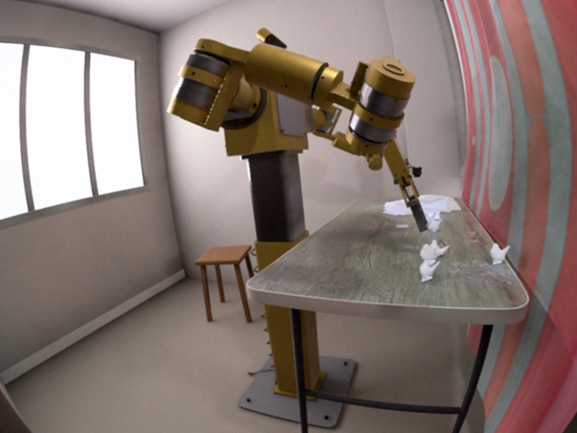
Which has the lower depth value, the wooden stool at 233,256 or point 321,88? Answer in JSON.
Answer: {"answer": "point 321,88"}
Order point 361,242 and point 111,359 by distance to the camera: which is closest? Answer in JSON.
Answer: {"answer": "point 361,242"}
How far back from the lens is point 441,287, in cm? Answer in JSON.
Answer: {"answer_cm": 48.1}
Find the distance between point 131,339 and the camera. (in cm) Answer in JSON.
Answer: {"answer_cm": 156.9}
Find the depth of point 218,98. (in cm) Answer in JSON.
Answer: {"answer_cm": 47.2}
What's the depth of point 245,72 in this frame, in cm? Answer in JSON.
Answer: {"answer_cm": 44.1}
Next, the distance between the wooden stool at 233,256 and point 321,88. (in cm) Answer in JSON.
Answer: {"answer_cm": 147.5}
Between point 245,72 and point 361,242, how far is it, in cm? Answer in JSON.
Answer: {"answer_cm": 57.9}
